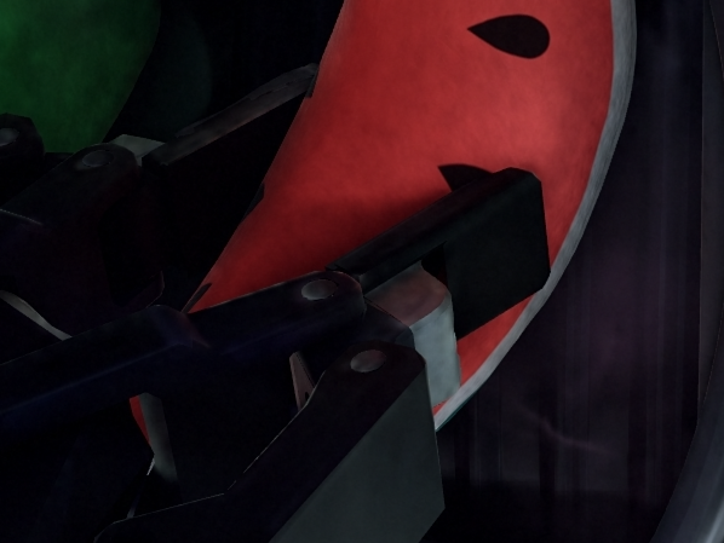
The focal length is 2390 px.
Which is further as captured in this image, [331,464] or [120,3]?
[120,3]

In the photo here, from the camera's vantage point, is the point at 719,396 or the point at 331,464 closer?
the point at 331,464

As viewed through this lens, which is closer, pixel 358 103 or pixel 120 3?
pixel 358 103

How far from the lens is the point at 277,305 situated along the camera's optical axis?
0.336 m

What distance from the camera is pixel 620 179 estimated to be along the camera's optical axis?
1.318 feet

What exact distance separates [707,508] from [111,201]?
4.03 inches

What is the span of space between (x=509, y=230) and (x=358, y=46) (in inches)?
1.41

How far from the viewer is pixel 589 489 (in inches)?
16.02

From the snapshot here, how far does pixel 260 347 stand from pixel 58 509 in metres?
0.037

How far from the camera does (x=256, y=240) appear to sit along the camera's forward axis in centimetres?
36.5

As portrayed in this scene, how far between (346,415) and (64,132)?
0.438ft

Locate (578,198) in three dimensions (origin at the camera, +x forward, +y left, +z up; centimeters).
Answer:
(37.0, -3.3, 1.1)

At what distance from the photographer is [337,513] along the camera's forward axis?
0.307m

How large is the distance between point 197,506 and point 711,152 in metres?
0.110

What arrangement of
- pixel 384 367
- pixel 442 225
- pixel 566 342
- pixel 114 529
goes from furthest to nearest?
pixel 566 342 > pixel 442 225 > pixel 384 367 > pixel 114 529

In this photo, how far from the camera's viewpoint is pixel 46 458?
31.9 cm

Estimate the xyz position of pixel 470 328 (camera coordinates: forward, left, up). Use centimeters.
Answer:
(36.3, -1.6, -0.9)

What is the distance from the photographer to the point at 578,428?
40.7 cm

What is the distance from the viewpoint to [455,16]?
355 mm

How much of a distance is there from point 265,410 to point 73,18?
4.72 inches

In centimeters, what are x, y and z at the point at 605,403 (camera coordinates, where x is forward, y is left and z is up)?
(40.4, -4.1, -2.2)

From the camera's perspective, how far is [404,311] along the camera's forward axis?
0.340 m

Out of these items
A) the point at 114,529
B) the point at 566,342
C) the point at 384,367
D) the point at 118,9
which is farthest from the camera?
the point at 118,9
